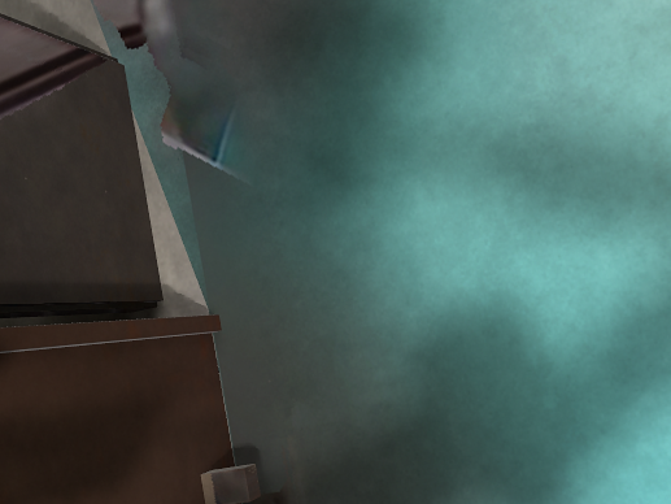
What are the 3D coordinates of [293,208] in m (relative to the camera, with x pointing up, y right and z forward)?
(0.056, -0.053, 1.228)

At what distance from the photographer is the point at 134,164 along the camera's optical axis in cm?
129.3

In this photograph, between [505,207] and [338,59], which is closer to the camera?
[505,207]

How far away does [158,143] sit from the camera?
1.302 m

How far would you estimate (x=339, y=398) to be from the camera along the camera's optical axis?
1197 mm

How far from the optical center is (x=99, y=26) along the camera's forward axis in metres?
1.346

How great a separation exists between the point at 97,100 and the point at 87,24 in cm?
17.2

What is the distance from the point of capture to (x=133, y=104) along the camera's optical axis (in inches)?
51.92

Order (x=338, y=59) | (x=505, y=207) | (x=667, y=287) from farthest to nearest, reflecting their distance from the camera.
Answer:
(x=338, y=59)
(x=505, y=207)
(x=667, y=287)

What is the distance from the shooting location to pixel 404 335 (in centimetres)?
117.0

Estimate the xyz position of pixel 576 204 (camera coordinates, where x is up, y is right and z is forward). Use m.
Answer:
(0.055, 0.279, 1.101)

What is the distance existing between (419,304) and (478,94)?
263mm

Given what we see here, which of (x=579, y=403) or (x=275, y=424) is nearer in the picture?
(x=579, y=403)

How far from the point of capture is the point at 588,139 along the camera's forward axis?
109.8 cm

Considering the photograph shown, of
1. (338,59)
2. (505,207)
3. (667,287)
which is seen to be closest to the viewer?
(667,287)

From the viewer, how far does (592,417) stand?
1.087 metres

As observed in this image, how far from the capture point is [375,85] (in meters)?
1.194

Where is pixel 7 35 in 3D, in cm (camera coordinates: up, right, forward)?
(24.6, -37.3, 109.6)

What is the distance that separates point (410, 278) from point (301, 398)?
0.685ft

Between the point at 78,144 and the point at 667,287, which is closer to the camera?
the point at 667,287

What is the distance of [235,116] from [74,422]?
47.8cm

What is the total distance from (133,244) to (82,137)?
0.153m

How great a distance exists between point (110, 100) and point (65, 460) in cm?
52.5
